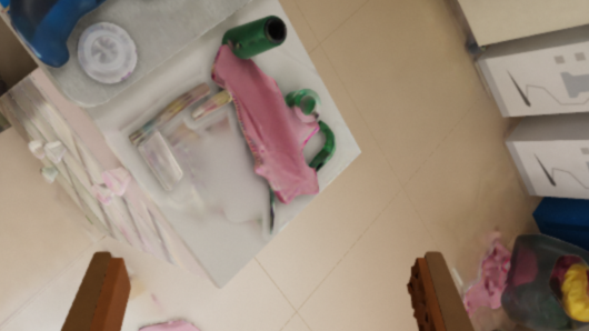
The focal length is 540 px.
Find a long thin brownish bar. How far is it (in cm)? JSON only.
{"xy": [195, 93], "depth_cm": 71.7}
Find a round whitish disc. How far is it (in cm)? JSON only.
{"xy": [118, 59], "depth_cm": 62.3}
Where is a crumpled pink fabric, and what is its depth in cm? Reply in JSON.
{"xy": [280, 129], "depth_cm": 78.0}
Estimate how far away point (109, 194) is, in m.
0.824
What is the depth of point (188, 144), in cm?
72.9
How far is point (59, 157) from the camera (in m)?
0.906
